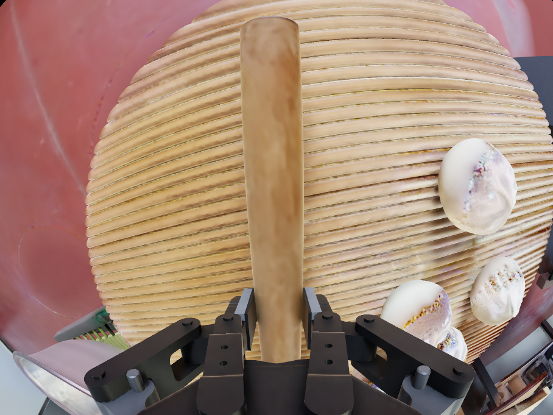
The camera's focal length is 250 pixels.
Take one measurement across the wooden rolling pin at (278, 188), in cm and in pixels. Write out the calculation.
Physical span ≈ 2.7 cm
Edge pixels: (245, 190), (303, 188)
Span in the image = √((303 - 245)² + (190 - 188)²) = 58 px
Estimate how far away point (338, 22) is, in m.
0.11
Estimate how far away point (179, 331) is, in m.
0.09
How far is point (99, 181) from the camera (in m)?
0.14
